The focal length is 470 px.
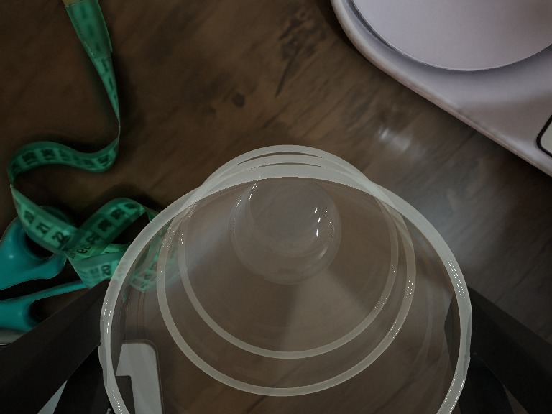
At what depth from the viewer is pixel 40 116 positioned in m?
0.277

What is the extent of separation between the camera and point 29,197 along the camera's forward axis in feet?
0.934

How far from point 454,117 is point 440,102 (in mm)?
29

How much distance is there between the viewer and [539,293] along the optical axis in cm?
29.0

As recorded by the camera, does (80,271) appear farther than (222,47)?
No

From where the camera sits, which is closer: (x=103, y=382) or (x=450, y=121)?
(x=103, y=382)

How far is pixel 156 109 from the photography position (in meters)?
0.275

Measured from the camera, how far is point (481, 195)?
280 mm

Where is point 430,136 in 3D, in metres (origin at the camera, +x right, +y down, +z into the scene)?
(0.090, -0.041, 0.275)

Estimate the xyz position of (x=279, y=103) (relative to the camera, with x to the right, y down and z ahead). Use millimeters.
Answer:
(2, -60, 273)

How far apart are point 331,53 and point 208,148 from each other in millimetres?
89

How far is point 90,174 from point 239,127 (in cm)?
9.4

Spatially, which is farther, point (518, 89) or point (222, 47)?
point (222, 47)

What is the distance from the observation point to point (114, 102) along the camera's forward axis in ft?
0.860

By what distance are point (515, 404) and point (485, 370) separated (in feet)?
0.817

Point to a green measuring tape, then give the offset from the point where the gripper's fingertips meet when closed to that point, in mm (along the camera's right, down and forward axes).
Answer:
(93,235), offset (-108, -6, 162)

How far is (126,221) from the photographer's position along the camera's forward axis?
0.915 ft

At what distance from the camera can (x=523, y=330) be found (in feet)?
0.280
